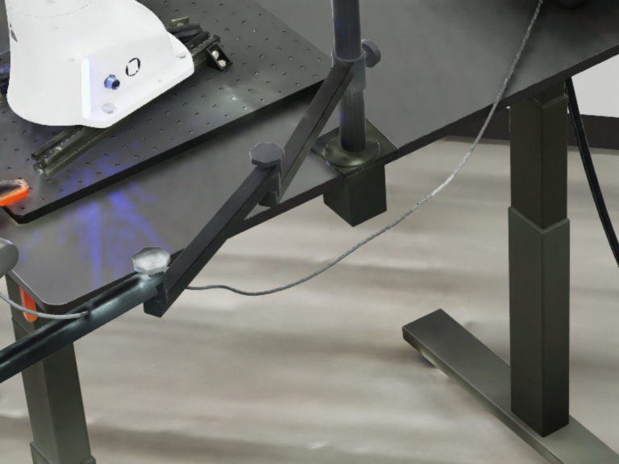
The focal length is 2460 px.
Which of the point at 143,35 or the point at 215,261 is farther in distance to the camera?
the point at 215,261

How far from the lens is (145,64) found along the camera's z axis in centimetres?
288.7

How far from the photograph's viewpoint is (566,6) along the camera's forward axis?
120.30 inches

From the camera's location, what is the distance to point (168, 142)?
2869 mm

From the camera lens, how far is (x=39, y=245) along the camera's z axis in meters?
2.752

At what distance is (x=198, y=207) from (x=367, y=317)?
1351 millimetres

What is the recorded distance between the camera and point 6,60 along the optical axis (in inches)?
119.08

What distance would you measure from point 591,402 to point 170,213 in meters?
1.322

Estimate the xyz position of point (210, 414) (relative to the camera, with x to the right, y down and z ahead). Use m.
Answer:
(-0.158, 0.293, 3.945)

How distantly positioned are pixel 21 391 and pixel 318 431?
50.0 cm

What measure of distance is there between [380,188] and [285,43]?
26.3cm

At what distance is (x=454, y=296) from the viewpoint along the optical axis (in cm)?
414.1

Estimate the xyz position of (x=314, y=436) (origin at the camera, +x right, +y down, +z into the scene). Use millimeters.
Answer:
(8, 323, 3893)

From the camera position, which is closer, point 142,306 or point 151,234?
point 151,234

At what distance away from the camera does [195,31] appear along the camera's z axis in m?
3.002

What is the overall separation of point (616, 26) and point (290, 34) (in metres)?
0.401

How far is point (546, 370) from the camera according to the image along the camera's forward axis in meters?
3.658

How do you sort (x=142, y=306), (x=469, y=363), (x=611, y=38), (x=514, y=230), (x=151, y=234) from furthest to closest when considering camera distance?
(x=142, y=306) → (x=469, y=363) → (x=514, y=230) → (x=611, y=38) → (x=151, y=234)

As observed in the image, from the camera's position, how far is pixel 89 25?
110.60 inches

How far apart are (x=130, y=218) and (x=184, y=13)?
40.1cm

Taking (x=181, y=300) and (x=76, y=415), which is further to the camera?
(x=181, y=300)

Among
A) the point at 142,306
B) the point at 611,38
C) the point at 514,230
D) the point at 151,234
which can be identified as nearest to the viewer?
the point at 151,234

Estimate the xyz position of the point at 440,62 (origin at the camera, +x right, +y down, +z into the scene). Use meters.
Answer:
(0.159, -0.206, 2.986)
